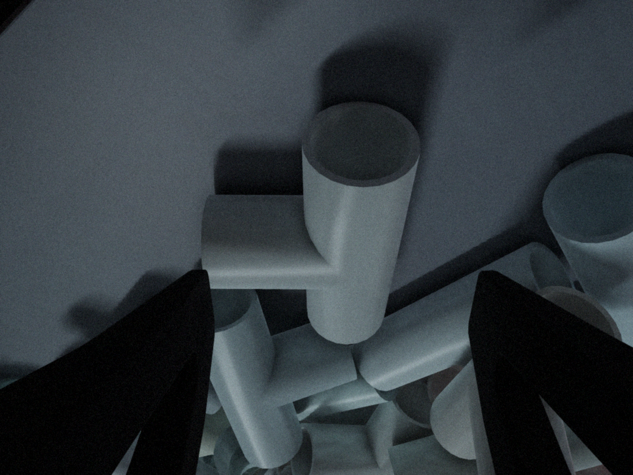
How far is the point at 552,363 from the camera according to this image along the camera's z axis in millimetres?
67

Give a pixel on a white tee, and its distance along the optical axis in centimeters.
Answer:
(326, 242), 12.4 centimeters

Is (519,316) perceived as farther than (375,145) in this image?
No

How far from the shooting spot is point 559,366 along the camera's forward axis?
0.066 meters

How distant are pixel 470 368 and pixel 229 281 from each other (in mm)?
74

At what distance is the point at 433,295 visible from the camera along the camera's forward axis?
0.580 ft

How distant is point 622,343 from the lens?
6.4 centimetres

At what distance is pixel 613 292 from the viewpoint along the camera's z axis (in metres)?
0.138

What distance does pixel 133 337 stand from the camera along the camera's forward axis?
0.214 feet

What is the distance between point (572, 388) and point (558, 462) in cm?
2.4

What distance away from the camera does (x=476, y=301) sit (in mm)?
97

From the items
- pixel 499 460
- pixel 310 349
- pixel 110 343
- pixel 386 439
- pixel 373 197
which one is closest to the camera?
pixel 110 343

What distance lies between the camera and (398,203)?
0.114m

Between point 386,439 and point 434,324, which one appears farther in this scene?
point 386,439

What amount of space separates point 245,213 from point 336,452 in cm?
12.3

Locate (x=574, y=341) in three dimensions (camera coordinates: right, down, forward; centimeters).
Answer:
(3.0, 1.2, 6.4)

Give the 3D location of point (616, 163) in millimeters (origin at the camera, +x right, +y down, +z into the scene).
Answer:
(70, -17, 128)
